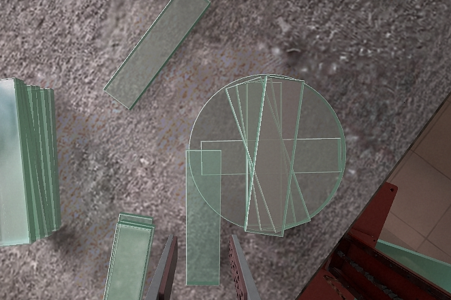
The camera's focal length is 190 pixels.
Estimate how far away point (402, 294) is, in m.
0.46
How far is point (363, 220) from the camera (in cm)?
68.6
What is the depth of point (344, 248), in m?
0.63
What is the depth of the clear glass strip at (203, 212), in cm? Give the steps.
Physical size ≈ 12.1 cm
Edge pixels: (203, 149), (203, 285)
Size in the image = 285 - 149 = 136 px
Distance from the camera = focal length × physical size / size in the image = 190 × 12.1 / 136 = 16.9 cm
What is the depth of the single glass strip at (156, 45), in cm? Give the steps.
Physical size ≈ 3.0 cm
Edge pixels: (143, 36), (171, 57)
Size in the image = √((171 - 143)² + (57 - 36)²) = 35 px
Distance from the camera = focal length × physical size / size in the image = 190 × 3.0 / 35 = 16.3 cm
